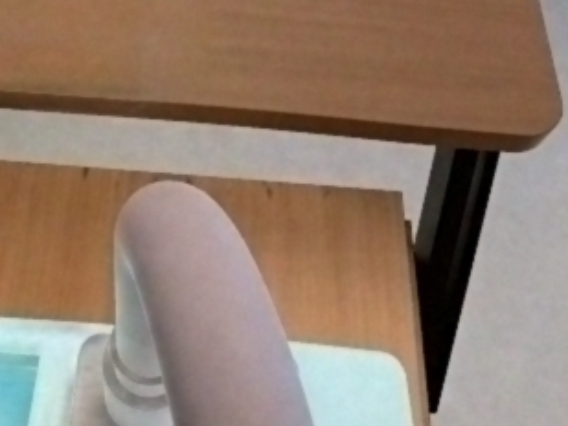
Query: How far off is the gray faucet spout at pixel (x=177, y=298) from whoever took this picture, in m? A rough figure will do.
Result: 0.11 m
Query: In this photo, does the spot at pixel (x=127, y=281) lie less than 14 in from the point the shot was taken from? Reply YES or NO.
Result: YES
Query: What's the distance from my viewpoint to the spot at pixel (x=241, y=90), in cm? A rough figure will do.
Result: 33 cm
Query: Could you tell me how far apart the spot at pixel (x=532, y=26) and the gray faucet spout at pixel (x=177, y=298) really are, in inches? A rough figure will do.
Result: 12 in
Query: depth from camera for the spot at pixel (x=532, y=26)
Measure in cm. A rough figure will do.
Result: 37 cm
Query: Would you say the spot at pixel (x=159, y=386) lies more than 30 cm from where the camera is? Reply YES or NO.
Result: NO
